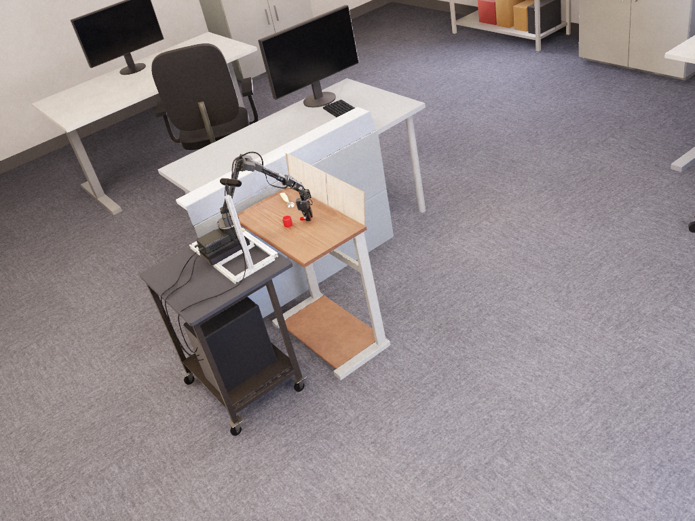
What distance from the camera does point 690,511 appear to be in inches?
99.68

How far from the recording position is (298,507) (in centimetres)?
284.9

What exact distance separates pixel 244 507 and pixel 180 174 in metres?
1.805

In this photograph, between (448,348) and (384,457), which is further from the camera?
(448,348)

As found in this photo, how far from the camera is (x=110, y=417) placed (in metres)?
3.455

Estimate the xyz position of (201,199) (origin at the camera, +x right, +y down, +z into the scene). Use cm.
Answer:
(-68.7, -28.8, 334.7)

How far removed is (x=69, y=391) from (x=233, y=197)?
4.368 ft

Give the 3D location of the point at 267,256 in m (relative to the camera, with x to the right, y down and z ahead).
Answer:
(-0.347, -0.016, 3.075)

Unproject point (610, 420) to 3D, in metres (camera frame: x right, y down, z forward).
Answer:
(1.073, 0.652, 2.908)

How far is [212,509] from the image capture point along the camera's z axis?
2917mm

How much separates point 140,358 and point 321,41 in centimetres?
203.7

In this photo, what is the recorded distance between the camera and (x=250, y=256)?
9.695ft

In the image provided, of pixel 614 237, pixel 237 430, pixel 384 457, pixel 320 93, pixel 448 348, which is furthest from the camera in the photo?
pixel 320 93

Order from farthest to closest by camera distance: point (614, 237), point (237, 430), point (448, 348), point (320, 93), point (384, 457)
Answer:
1. point (320, 93)
2. point (614, 237)
3. point (448, 348)
4. point (237, 430)
5. point (384, 457)

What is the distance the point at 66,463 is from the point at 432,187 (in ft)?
8.781

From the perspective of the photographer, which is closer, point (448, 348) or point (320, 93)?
point (448, 348)

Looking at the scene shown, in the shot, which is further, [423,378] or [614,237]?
[614,237]

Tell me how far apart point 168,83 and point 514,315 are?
2.514 metres

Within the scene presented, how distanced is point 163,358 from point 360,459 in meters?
1.304

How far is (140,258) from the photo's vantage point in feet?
14.994

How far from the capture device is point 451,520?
8.781 feet

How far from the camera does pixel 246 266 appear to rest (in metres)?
3.045

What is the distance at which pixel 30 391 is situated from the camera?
12.215ft
